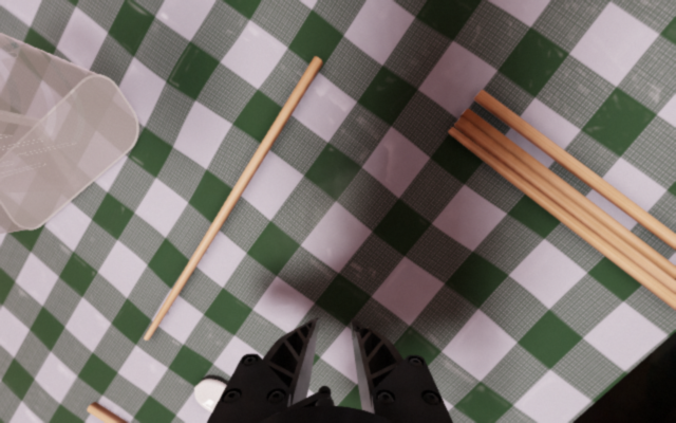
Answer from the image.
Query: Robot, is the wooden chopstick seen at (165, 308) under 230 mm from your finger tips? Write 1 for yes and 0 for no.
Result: 1
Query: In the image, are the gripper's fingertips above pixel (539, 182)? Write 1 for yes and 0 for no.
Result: 0
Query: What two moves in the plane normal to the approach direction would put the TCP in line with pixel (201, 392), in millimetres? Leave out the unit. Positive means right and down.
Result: [-101, 73]
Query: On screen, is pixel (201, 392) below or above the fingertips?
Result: below
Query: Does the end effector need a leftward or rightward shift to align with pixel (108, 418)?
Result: left
